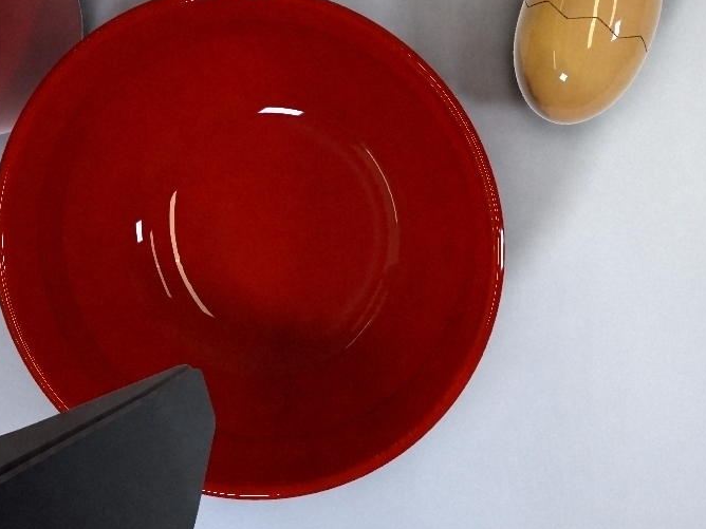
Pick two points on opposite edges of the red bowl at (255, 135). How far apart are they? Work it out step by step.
True size ≈ 16.4 cm
Edges: (24, 107), (477, 365)
Size in pixels = √((477 - 24)² + (365 - 107)²) = 521 px
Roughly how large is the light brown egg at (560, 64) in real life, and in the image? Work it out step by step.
True size ≈ 3.9 cm
Edges: (513, 49), (628, 87)
Size in pixels = √((628 - 513)² + (87 - 49)²) = 121 px
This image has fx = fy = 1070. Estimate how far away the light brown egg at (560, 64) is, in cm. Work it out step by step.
Depth = focal length × true size / size in pixels = 1070 × 3.9 / 121 = 34.5 cm
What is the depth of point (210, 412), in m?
0.135
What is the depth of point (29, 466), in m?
0.083
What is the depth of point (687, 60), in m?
0.375
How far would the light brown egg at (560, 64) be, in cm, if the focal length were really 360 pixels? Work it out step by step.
Depth = focal length × true size / size in pixels = 360 × 3.9 / 121 = 11.6 cm
